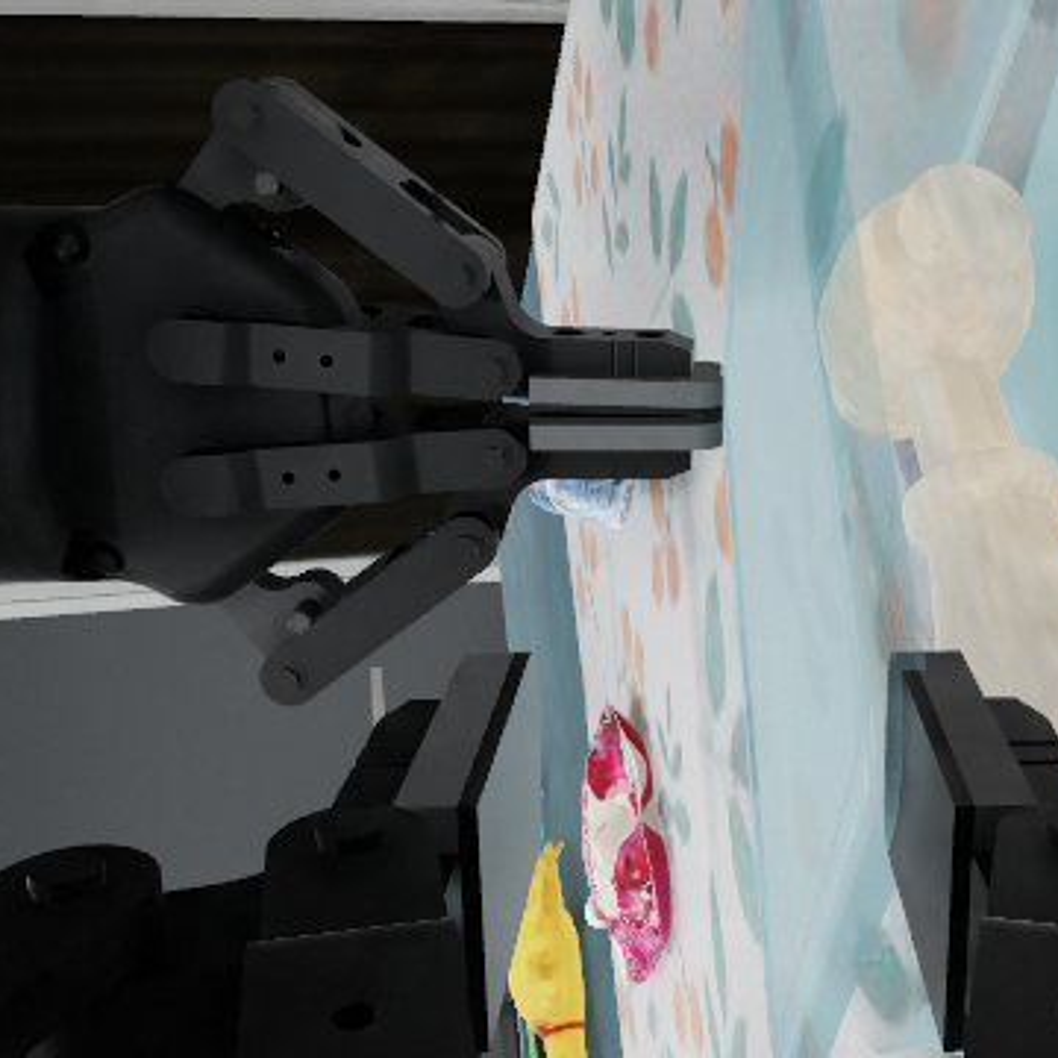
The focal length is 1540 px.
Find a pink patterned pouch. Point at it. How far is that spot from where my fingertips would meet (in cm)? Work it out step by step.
Where the fingertips would meet: at (712, 764), depth ≈ 15.2 cm
Pink patterned pouch: at (618, 789), depth ≈ 58.9 cm
Forward = object depth − fingertip depth = 58.9 − 15.2 = 43.7 cm
Right of the fingertips ≈ -3.7 cm
Down from the fingertips ≈ 7.6 cm
Distance = √(forward² + right² + down²) = √(43.7² + (-3.7)² + 7.6²) = 44.5 cm
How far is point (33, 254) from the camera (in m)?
0.291
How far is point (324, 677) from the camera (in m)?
0.315
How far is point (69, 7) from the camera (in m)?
1.274
